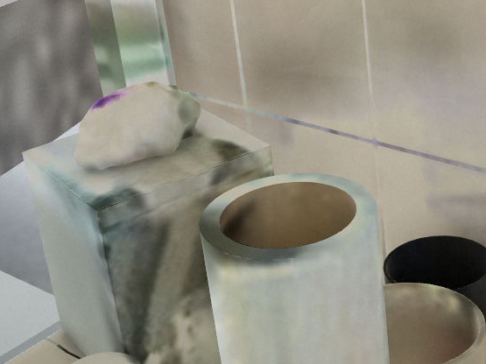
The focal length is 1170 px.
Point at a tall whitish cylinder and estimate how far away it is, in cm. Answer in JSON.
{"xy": [296, 289], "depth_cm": 33.4}
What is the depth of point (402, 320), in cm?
62.2
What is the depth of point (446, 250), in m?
0.683
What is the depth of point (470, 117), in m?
0.664
